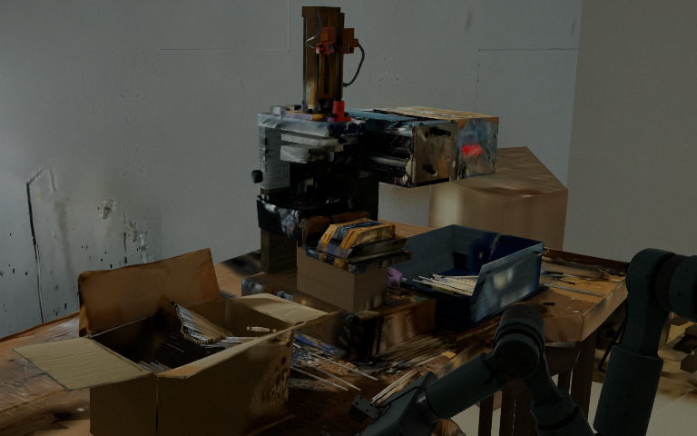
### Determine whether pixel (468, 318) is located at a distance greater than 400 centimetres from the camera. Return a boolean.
false

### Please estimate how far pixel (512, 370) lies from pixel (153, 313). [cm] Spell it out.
seventy centimetres

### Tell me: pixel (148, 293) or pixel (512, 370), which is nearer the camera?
pixel (512, 370)

